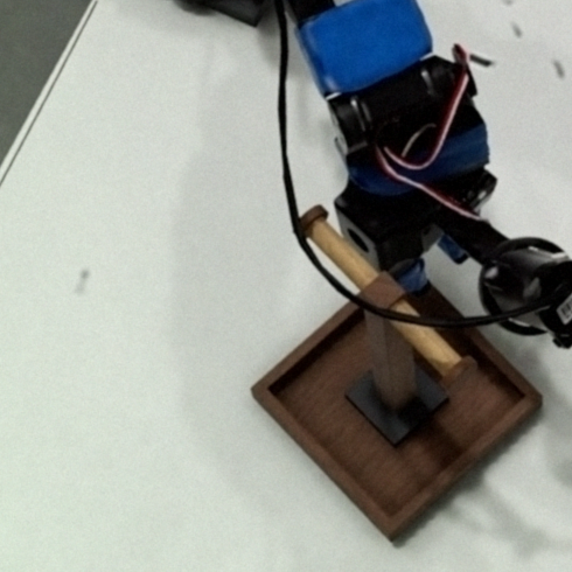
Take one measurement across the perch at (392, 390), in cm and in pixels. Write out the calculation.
Real span ≈ 10.2 cm
Edges: (327, 319), (467, 473)
Span in pixels = sqrt((467 - 327)^2 + (473 - 319)^2) = 208 px
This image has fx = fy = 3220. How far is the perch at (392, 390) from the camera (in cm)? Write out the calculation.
Distance = focal length * real span / span in pixels = 3220 * 10.2 / 208 = 157.9 cm
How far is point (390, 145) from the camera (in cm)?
141.4
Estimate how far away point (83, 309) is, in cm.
158.3
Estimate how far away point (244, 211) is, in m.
1.602
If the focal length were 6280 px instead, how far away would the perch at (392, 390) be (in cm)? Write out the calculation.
Distance = focal length * real span / span in pixels = 6280 * 10.2 / 208 = 308.0 cm
